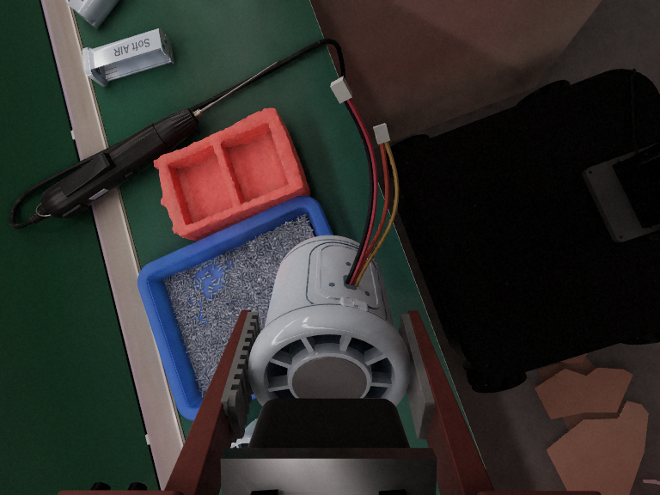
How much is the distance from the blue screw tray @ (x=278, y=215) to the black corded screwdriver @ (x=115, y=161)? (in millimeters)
About 201 millimetres apart.
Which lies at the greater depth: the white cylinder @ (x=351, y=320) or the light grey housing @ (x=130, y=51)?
Farther: the light grey housing
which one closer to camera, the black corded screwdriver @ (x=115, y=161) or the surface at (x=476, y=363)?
The black corded screwdriver @ (x=115, y=161) is in front.
